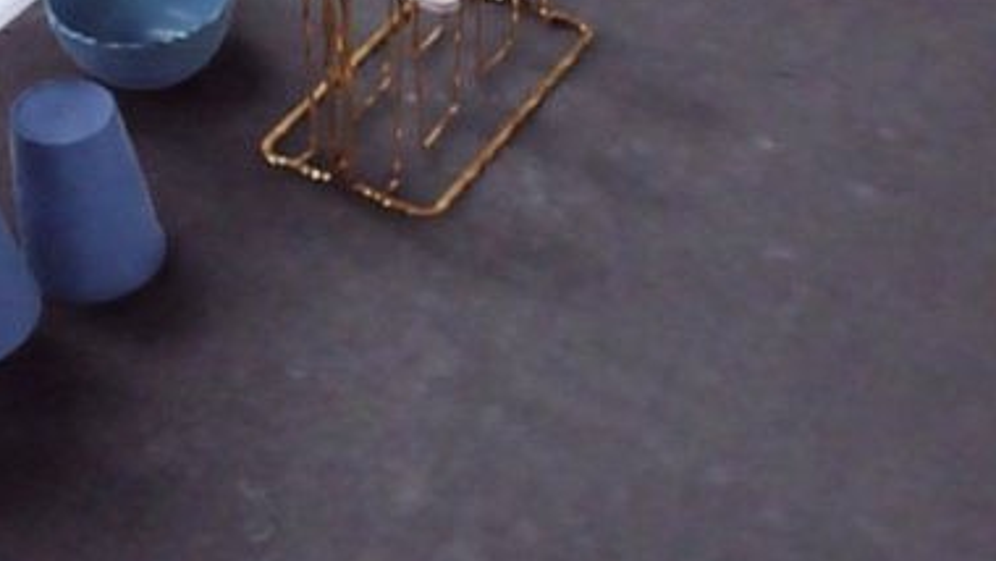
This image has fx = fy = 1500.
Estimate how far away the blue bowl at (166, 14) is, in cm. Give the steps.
Physical size ≈ 11.9 cm
Edge pixels: (47, 14), (230, 14)
Size in the image = 230 − 47 = 183 px
Distance from the camera = focal length × physical size / size in the image = 1500 × 11.9 / 183 = 97.5 cm
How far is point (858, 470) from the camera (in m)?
0.798
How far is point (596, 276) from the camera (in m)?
0.893
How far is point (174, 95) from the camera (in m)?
0.995
